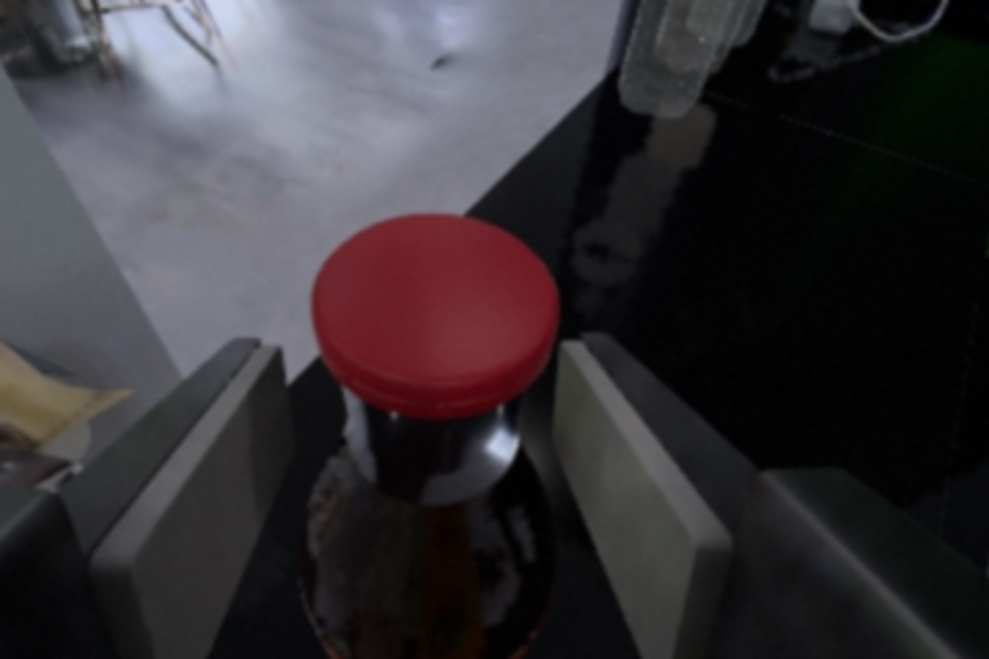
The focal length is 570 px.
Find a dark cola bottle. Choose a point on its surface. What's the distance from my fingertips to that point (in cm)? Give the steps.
Where the fingertips would meet: at (422, 394), depth ≈ 8.9 cm
Dark cola bottle: at (427, 643), depth ≈ 9.8 cm
Ahead = object depth − fingertip depth = 9.8 − 8.9 = 0.9 cm
Right of the fingertips ≈ 0.0 cm
Down from the fingertips ≈ 4.2 cm
Total distance = √(ahead² + right² + down²) = √(0.9² + 0.0² + 4.2²) = 4.3 cm
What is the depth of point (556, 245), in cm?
37.7
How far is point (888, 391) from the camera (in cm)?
31.9
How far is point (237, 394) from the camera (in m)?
0.07
